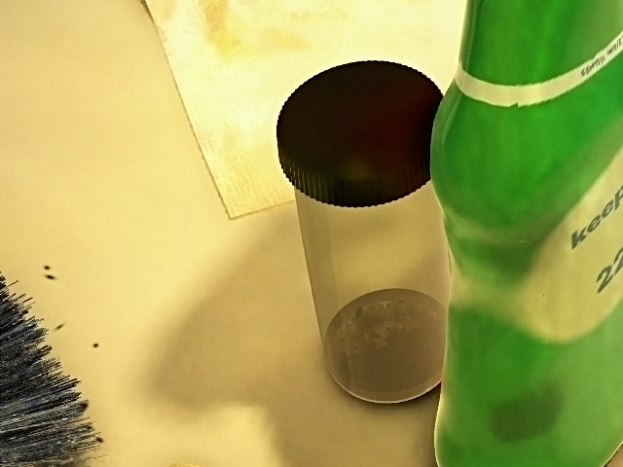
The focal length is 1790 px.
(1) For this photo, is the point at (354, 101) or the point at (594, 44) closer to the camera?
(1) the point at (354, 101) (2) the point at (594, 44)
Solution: 2
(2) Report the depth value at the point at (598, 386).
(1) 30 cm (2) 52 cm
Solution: 2
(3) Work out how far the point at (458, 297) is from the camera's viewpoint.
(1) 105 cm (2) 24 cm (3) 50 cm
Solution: 3
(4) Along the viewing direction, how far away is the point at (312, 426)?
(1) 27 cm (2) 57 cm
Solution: 2
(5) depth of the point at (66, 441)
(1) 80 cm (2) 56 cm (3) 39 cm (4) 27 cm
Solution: 2
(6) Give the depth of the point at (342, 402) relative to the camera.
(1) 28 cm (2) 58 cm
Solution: 2
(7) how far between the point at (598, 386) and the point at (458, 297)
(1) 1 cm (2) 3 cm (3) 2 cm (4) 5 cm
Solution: 4
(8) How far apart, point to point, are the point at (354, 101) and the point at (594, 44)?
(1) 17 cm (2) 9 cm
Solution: 2
